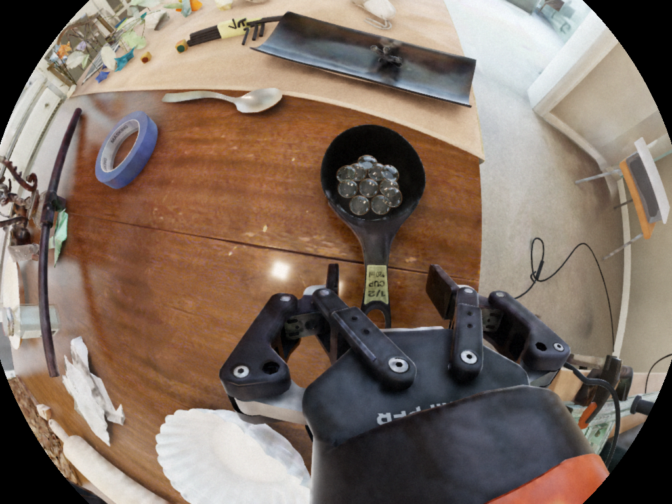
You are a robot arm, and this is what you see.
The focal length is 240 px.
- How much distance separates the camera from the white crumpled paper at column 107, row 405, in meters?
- Roughly 0.177 meters from the viewpoint.
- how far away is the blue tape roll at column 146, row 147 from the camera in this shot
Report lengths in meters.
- It's roughly 0.213 meters from the lens.
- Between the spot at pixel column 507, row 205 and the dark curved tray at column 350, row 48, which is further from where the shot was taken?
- Looks like the spot at pixel column 507, row 205.
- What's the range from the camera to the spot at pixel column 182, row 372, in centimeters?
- Its depth is about 18.9 centimeters.
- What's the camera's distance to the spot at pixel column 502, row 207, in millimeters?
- I'd say 1005 millimeters.
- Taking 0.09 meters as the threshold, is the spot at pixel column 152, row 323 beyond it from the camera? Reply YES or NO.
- YES
